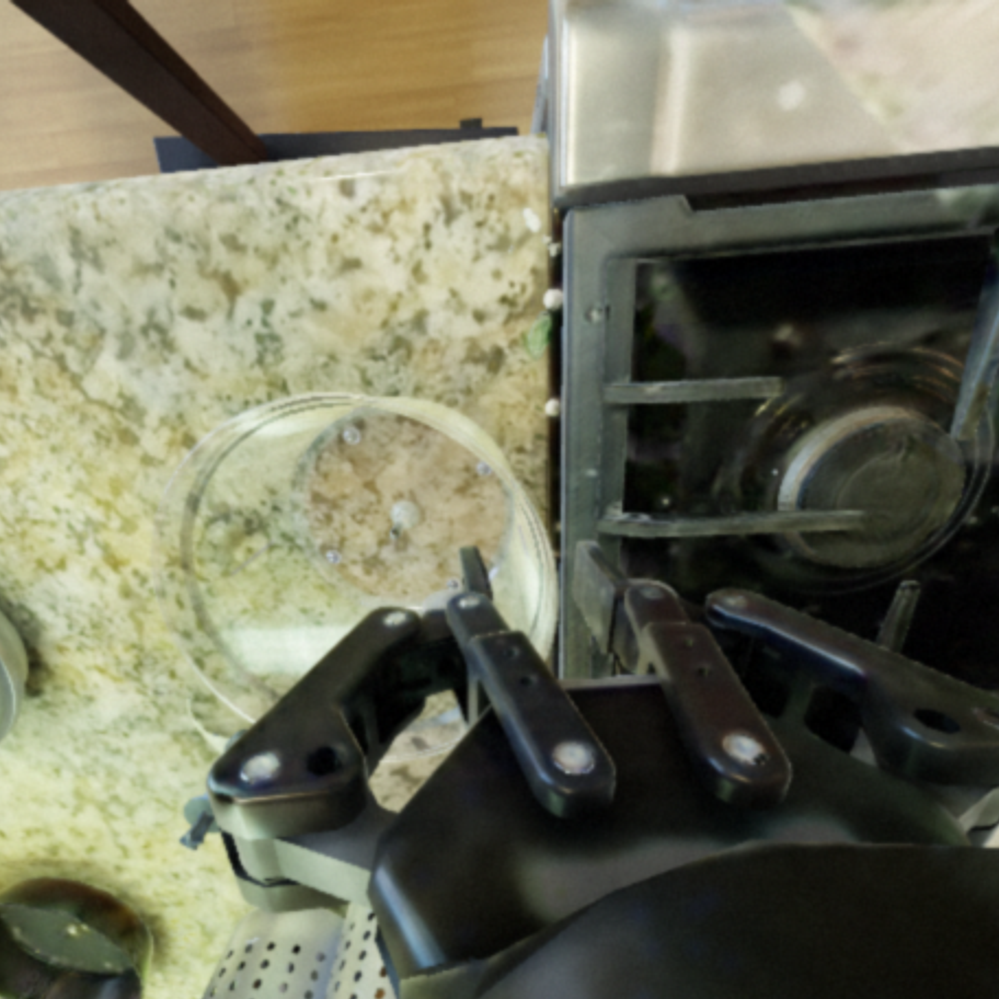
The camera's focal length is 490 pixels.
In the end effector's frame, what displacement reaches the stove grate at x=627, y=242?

0.045 meters right, 0.107 meters up, 0.062 meters forward

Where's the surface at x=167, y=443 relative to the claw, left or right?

left

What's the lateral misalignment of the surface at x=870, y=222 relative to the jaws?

0.131 meters right

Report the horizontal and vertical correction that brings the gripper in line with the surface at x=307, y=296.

0.086 meters left, 0.091 meters up

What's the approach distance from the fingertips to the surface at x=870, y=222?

0.051 meters

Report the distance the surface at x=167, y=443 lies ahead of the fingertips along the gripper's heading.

0.112 meters

